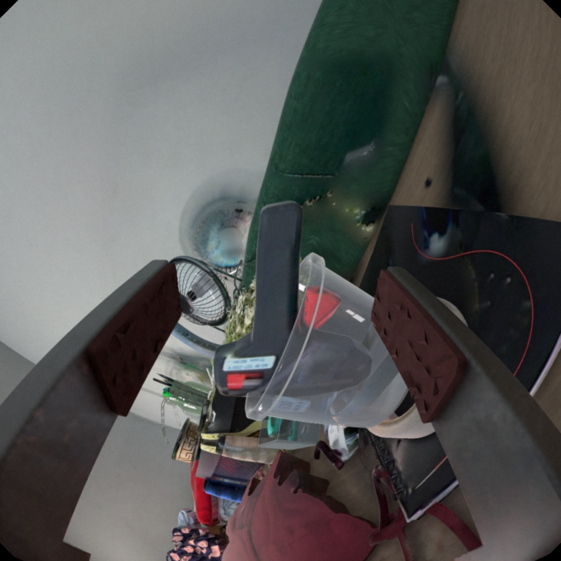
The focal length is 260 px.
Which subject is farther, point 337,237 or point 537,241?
point 337,237

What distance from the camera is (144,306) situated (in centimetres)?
5.0

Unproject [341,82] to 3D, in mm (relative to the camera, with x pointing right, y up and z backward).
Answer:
(65, 210, -221)

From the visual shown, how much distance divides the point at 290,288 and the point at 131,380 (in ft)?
0.362

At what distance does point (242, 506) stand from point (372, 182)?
19.71 inches

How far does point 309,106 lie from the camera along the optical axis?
0.784ft

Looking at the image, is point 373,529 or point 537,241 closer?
point 537,241

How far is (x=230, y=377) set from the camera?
170 millimetres

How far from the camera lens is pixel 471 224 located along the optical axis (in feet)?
0.467

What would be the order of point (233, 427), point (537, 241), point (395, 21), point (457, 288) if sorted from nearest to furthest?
point (537, 241), point (457, 288), point (395, 21), point (233, 427)

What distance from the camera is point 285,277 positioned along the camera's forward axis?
0.473 ft

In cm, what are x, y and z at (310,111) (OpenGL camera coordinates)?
(3.2, 18.0, -24.2)

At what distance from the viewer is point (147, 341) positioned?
2.01 inches

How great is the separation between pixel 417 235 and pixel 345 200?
10.6cm

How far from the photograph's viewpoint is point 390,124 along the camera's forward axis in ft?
0.790

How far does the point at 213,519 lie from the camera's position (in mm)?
487

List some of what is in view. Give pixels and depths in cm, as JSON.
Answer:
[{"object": "maroon garment", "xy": [258, 530], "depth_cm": 21.9}, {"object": "black desk fan", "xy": [211, 293], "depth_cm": 40.9}]

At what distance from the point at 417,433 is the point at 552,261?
11.8cm
